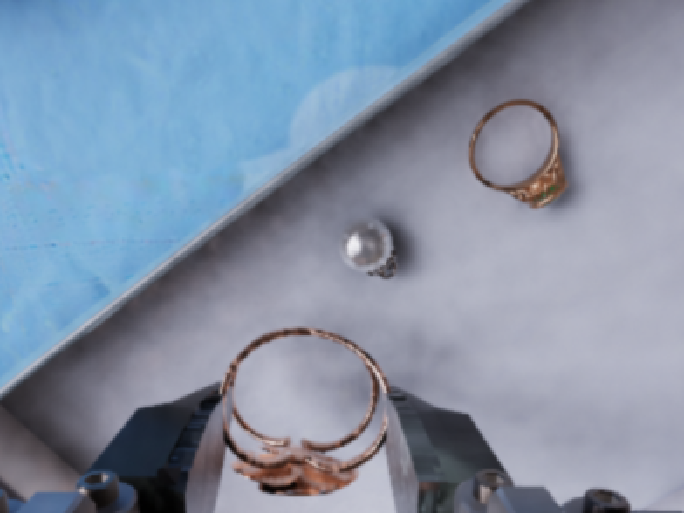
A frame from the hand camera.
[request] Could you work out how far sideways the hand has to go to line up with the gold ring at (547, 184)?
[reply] That's 5.9 centimeters right.
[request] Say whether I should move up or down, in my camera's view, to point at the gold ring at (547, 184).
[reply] Up, in its own frame.
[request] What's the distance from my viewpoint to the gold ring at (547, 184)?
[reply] Roughly 13.3 centimeters.
